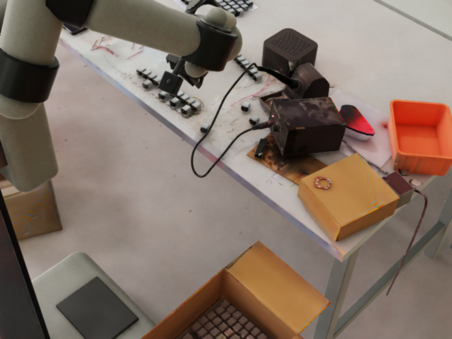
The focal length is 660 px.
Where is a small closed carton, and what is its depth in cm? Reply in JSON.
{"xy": [371, 200], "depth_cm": 137.1}
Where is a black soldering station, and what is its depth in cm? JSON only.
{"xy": [321, 127], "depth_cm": 147.3}
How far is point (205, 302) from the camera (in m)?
1.540
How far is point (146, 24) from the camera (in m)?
0.965
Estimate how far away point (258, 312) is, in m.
1.477
